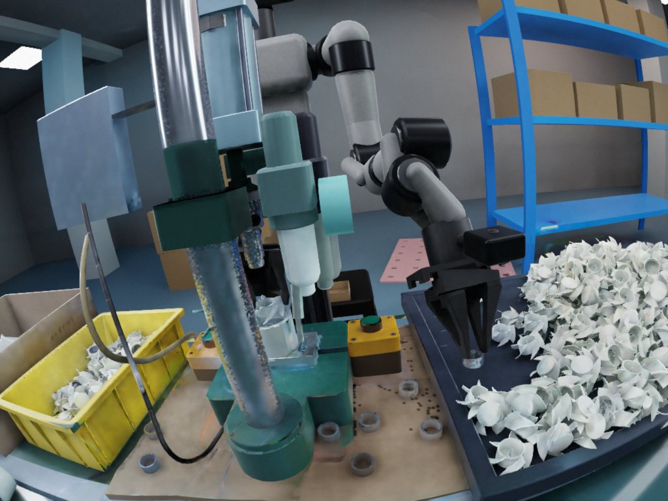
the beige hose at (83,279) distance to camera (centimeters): 28
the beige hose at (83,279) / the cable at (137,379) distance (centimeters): 12
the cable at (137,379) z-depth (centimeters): 26
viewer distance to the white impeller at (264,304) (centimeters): 40
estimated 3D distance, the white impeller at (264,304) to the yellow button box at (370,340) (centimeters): 14
